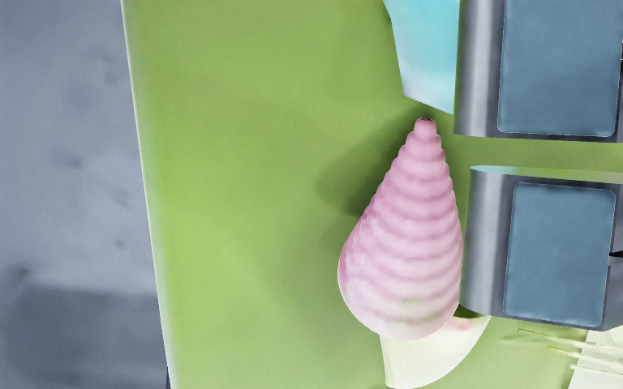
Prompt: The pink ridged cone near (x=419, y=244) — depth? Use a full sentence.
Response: In camera coordinates, the pink ridged cone near (x=419, y=244) has a depth of 21.9 cm.

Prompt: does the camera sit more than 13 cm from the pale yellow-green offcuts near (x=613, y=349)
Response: Yep.

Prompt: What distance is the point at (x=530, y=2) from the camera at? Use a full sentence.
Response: In this image, the depth of the point at (x=530, y=2) is roughly 11.3 cm.

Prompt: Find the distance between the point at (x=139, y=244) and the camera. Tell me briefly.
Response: The depth of the point at (x=139, y=244) is 148.0 cm.

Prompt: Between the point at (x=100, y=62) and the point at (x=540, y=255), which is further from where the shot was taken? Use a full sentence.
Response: In terms of distance to the camera, between the point at (x=540, y=255) and the point at (x=100, y=62) the larger belongs to the point at (x=100, y=62).

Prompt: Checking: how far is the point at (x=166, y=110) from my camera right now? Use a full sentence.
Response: Looking through the camera, the point at (x=166, y=110) is about 21.9 cm away.

